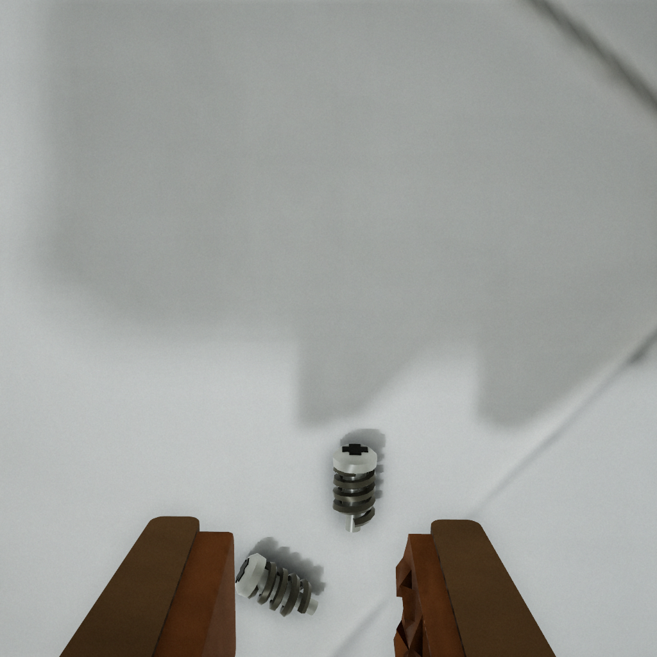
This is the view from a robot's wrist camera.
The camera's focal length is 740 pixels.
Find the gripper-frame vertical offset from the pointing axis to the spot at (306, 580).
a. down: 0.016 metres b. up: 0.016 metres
a.

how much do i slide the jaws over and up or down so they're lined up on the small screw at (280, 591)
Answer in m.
Left: 0.005 metres, then down: 0.016 metres

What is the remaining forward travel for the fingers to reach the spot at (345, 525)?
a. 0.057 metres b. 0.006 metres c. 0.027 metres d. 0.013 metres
c.

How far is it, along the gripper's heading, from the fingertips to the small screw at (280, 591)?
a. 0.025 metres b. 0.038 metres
a.

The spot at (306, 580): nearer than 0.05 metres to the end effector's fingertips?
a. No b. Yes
b.

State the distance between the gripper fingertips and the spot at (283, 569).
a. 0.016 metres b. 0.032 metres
b.

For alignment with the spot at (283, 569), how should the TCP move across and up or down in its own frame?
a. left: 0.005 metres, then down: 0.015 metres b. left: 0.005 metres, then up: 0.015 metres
a.

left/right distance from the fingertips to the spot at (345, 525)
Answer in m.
Right: 0.003 metres

